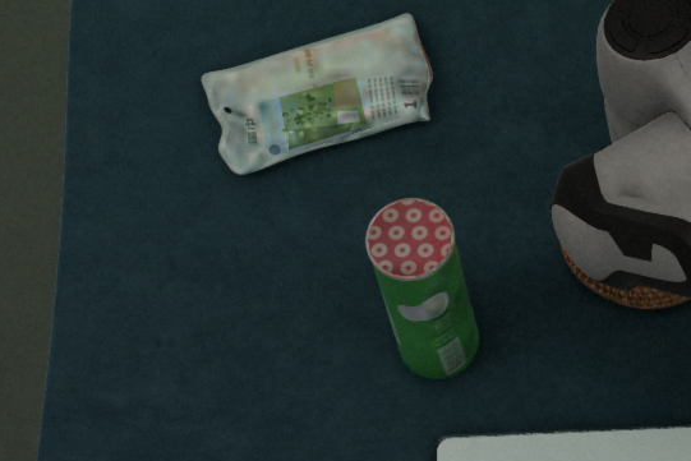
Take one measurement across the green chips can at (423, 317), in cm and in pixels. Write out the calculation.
Actual span ≈ 6.6 cm
Edge pixels: (392, 326), (471, 304)
Span in pixels = √((471 − 392)² + (326 − 304)²) = 82 px
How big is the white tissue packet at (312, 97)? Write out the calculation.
Actual span ≈ 18.5 cm
Edge pixels: (221, 124), (428, 63)
Span in pixels = √((428 − 221)² + (124 − 63)²) = 216 px
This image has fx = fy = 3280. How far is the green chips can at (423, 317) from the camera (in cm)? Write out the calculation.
Depth = focal length × actual span / span in pixels = 3280 × 6.6 / 82 = 264.0 cm
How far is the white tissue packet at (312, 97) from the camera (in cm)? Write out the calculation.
Depth = focal length × actual span / span in pixels = 3280 × 18.5 / 216 = 280.9 cm
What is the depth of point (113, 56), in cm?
289.8
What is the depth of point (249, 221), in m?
2.807
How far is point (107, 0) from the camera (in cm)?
292.3
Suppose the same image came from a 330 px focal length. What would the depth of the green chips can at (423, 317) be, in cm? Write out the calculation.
Depth = focal length × actual span / span in pixels = 330 × 6.6 / 82 = 26.6 cm
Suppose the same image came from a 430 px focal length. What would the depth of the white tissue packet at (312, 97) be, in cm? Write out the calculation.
Depth = focal length × actual span / span in pixels = 430 × 18.5 / 216 = 36.8 cm
